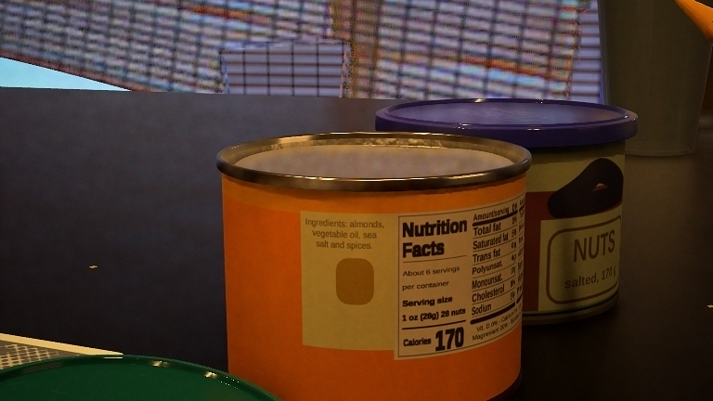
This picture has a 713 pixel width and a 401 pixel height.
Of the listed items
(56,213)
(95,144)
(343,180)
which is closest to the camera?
(343,180)

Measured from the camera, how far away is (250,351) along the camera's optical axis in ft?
0.813

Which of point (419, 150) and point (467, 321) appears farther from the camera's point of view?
point (419, 150)

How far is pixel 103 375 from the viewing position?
0.228 m

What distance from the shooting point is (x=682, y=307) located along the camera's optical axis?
33.0cm

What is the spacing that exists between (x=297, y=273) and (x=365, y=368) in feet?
0.092

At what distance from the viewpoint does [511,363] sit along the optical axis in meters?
0.254

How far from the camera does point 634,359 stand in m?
0.282

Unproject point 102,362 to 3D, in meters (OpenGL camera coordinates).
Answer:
(-0.061, -0.039, -0.233)

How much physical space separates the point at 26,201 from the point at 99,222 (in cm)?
7.2

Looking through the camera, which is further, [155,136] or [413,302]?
[155,136]

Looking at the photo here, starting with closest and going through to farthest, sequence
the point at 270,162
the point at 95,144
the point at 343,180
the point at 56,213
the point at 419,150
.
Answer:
1. the point at 343,180
2. the point at 270,162
3. the point at 419,150
4. the point at 56,213
5. the point at 95,144

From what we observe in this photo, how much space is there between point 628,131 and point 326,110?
637mm

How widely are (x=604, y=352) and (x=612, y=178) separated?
6.0 cm

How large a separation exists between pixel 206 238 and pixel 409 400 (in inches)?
8.45

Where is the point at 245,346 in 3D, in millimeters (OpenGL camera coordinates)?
(-28, -37, -249)

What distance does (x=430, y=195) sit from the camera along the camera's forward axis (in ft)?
0.742

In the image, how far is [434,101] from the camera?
371mm

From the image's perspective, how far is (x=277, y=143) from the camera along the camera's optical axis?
0.957 ft

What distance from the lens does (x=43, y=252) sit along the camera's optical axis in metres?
0.408

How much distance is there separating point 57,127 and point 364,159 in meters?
0.605

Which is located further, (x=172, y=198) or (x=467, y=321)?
(x=172, y=198)

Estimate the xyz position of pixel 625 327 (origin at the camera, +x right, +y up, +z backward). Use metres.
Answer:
(0.086, -0.040, -0.310)
